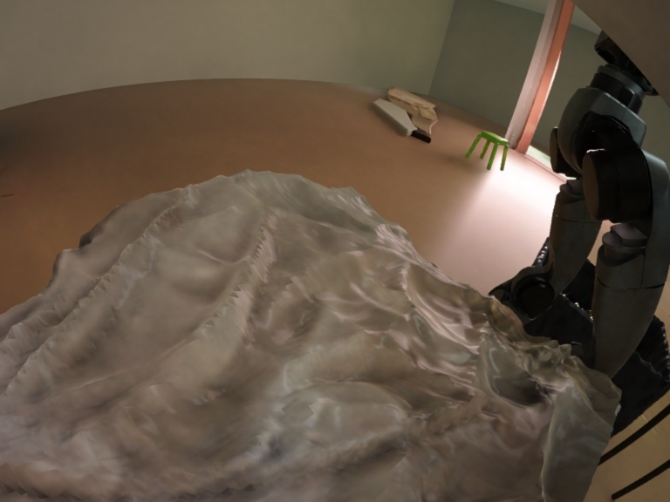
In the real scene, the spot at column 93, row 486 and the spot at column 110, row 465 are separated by 1.5 cm, point to point.
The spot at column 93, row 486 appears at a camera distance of 9.5 cm.
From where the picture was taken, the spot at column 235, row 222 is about 27.0 cm away.
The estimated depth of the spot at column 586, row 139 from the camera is 33.8 cm.
